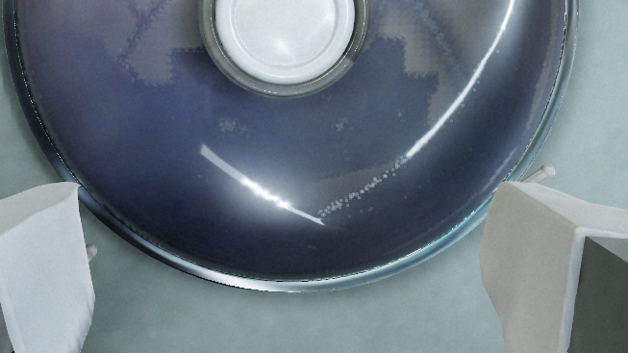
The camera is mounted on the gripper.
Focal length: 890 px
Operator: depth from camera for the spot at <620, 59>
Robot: Around 7.7 inches.
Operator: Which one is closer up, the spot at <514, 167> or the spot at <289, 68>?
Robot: The spot at <289, 68>.
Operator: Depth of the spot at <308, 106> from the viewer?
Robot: Around 7.1 inches.
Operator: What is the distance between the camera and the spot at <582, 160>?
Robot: Around 7.9 inches.
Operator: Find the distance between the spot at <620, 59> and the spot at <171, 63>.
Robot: Around 3.8 inches.
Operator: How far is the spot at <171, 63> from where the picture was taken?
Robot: Around 7.0 inches.
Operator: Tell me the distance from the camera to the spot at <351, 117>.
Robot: Around 7.2 inches.
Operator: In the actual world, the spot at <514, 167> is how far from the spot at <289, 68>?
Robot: Around 2.3 inches.
